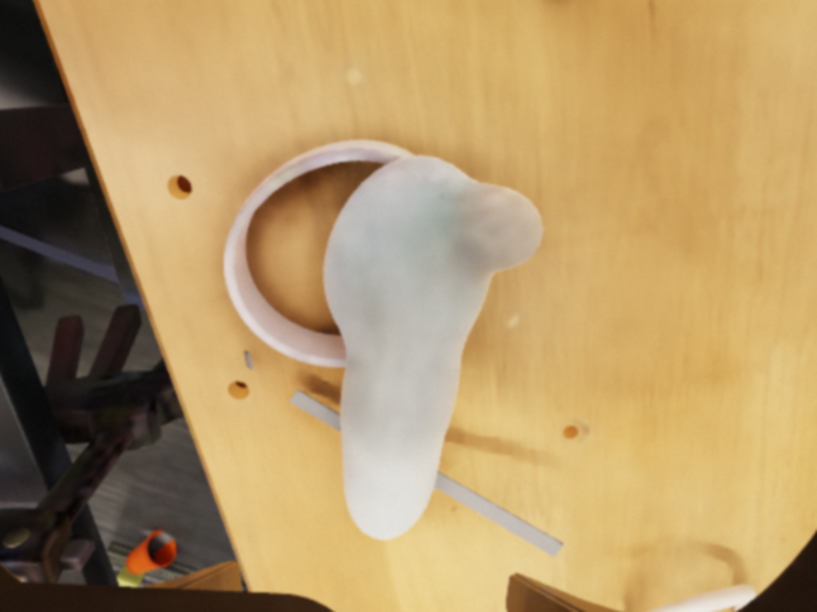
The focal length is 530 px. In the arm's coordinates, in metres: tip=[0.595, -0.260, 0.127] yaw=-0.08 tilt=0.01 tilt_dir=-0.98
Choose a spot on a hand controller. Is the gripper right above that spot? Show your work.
Hand controller: at (385, 255)
Spot straight below the gripper: (375, 493)
Gap right in the image ≈ 0.001 m
Gap up in the image ≈ 0.084 m
Image right, in the arm's axes = (cos(yaw), sin(yaw)) = (cos(-0.08), sin(-0.08)) = (0.997, -0.080)
Image up, in the arm's axes = (-sin(yaw), cos(yaw)) = (0.080, 0.997)
Move = gap right · image right + gap up · image up = 0.001 · (0.997, -0.080) + 0.084 · (0.080, 0.997) = (0.008, 0.084) m
New position = tip + move = (0.595, -0.260) + (0.008, 0.084) = (0.603, -0.176) m
Distance to move = √(0.008² + 0.084²) = 0.084 m
Lined up (within 0.02 m)? 0.084 ≥ 0.02, so no
